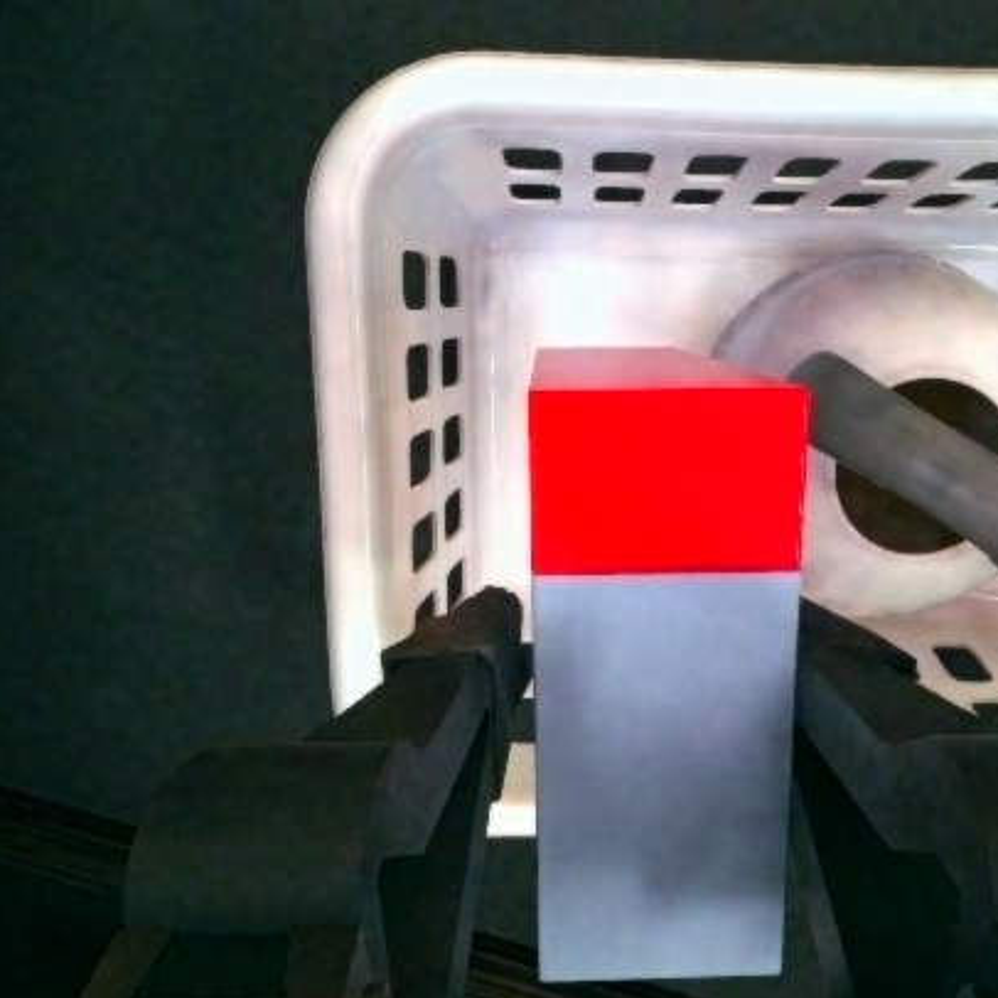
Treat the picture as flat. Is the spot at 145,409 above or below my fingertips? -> Above.
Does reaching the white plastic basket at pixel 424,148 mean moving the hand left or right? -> Left.
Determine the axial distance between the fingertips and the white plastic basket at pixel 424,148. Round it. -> 4 inches.
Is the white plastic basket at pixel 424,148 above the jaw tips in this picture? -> Yes.
